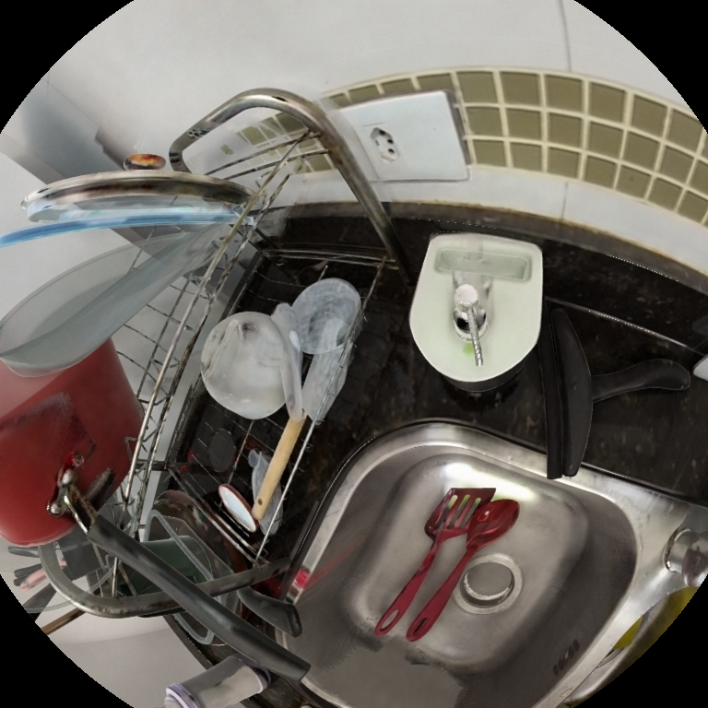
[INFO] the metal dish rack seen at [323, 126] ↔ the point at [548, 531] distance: 543mm
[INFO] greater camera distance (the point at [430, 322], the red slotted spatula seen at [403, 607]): the red slotted spatula seen at [403, 607]
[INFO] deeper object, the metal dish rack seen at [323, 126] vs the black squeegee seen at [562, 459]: the black squeegee
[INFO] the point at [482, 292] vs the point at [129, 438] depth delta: 57mm
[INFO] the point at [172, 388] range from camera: 181mm
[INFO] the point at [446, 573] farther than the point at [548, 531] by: 49mm
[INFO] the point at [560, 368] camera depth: 212mm
